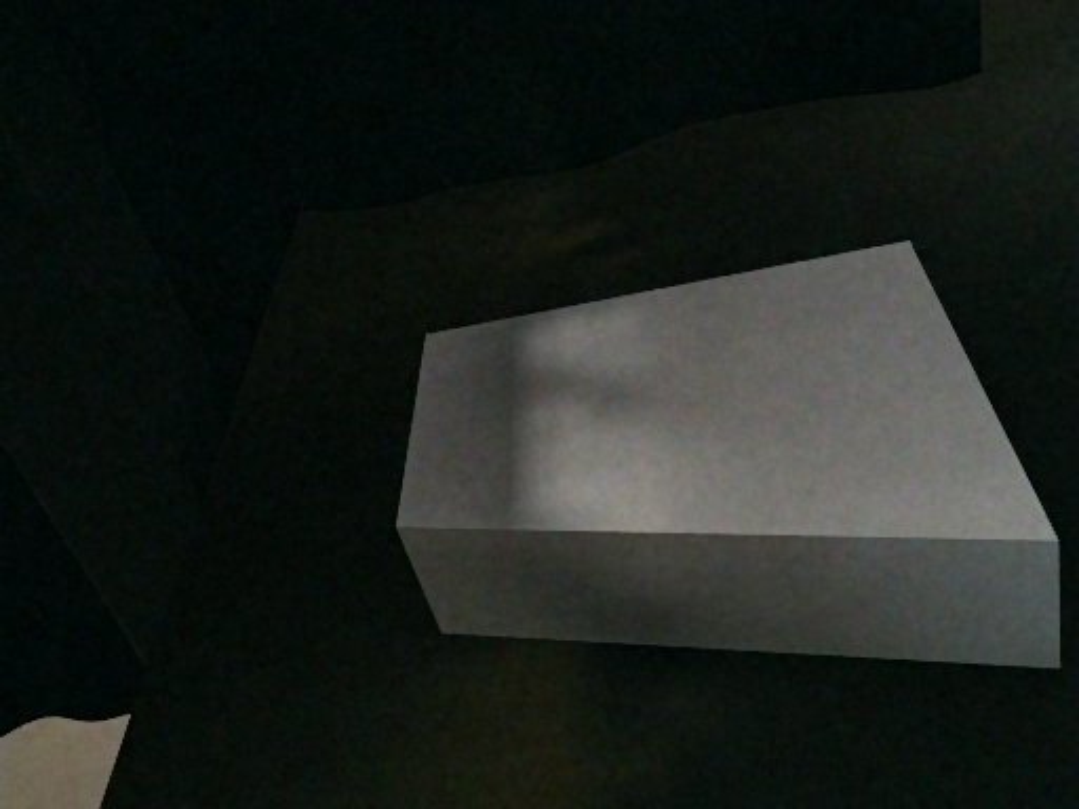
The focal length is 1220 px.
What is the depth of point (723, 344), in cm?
25.7
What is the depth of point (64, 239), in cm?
32.4
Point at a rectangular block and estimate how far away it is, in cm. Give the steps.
Pixel: (589, 435)
Edges: (413, 422), (1015, 456)
Span in the image = √((1015 - 413)² + (456 - 422)²) = 603 px
Actual span ≈ 12.1 cm
Depth = focal length × actual span / span in the image = 1220 × 12.1 / 603 = 24.5 cm
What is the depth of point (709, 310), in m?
0.269
